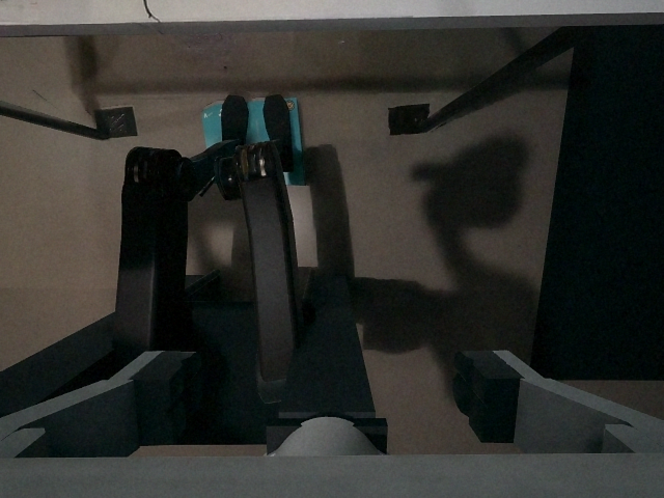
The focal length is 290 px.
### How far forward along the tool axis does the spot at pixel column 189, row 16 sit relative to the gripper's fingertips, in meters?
about 0.278 meters

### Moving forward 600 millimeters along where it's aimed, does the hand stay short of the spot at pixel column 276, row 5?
no

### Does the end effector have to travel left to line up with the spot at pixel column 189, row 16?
yes

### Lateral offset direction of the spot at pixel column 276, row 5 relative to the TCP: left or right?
left

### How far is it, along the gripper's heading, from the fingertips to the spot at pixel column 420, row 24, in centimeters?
about 29.1 centimeters

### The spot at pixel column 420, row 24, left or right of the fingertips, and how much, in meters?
right 0.111 meters

